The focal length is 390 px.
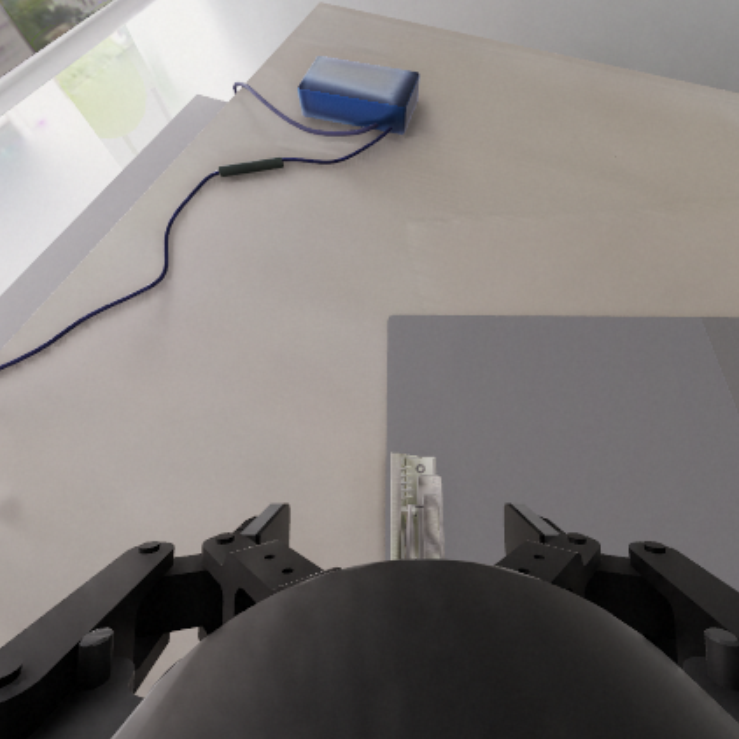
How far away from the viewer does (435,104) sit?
386 millimetres

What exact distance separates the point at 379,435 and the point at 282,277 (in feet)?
0.486

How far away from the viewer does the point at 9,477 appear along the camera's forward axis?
0.856 feet

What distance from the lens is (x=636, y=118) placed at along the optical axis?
1.202ft

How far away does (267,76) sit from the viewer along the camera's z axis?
0.414 m

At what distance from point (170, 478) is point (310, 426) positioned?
3.59 inches

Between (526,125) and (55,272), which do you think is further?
(55,272)

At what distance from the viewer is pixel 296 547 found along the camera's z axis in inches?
9.31

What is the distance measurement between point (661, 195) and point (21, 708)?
46.0cm

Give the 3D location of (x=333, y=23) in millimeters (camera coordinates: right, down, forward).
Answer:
(-41, -426, 450)

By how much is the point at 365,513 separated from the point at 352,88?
1.220 feet

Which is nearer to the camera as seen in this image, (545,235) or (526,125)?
(545,235)

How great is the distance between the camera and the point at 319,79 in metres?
0.360

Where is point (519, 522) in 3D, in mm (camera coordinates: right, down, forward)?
(54, 52, 138)

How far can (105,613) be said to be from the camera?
0.081m

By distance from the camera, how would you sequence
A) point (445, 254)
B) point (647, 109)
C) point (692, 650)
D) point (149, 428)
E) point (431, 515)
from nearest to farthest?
1. point (692, 650)
2. point (431, 515)
3. point (149, 428)
4. point (445, 254)
5. point (647, 109)

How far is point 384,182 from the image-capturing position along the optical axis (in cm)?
34.5

